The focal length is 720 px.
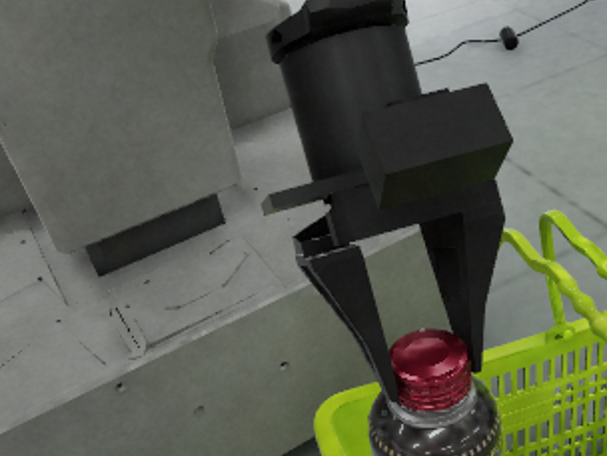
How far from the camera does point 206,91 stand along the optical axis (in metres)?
0.59

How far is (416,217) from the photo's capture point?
289 mm

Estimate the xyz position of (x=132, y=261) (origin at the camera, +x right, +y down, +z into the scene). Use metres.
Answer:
(-0.148, 0.031, 0.649)

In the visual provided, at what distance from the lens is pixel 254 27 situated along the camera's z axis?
766 mm

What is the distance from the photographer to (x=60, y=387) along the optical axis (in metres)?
0.54

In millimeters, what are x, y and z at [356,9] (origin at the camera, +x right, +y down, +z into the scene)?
(21, -84, 283)

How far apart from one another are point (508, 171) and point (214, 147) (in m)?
0.62

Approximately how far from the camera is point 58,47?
52.2 centimetres

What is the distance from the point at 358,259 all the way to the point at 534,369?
0.57 metres

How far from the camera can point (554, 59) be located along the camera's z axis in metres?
1.37

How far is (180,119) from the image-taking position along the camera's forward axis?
588 mm

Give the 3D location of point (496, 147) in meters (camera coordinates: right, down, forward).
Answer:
(0.060, -0.025, 0.219)

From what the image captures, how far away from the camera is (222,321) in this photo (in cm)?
56.6

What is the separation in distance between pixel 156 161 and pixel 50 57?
0.363ft

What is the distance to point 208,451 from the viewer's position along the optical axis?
0.62 metres

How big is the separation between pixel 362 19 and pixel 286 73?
0.131 ft
